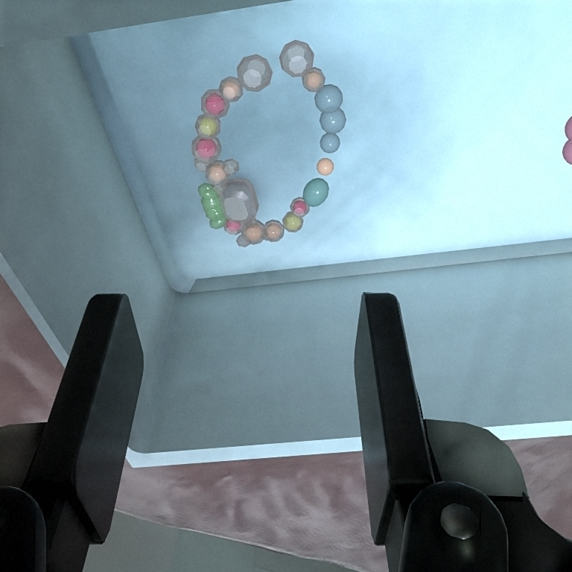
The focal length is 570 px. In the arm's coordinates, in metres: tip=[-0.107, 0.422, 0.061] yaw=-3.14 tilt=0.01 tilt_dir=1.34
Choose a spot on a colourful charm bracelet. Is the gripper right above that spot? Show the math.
Colourful charm bracelet: pixel (240, 213)
Spot straight below the gripper: (266, 44)
Offset right in the image ≈ -0.012 m
Offset up in the image ≈ -0.068 m
Image right, in the arm's axes = (cos(yaw), sin(yaw)) = (cos(-3.14), sin(-3.14)) = (-1.000, -0.002)
Image up, in the arm's axes = (-sin(yaw), cos(yaw)) = (0.002, -1.000)
Move = offset right * image right + offset up * image up = -0.012 * (-1.000, -0.002) + (-0.068) * (0.002, -1.000) = (0.012, 0.068) m
Goal = tip + move = (-0.107, 0.422) + (0.012, 0.068) = (-0.095, 0.490) m
Length of the move = sqrt(0.012^2 + 0.068^2) = 0.069 m
Lined up (within 0.02 m)? 0.069 >= 0.02, so no
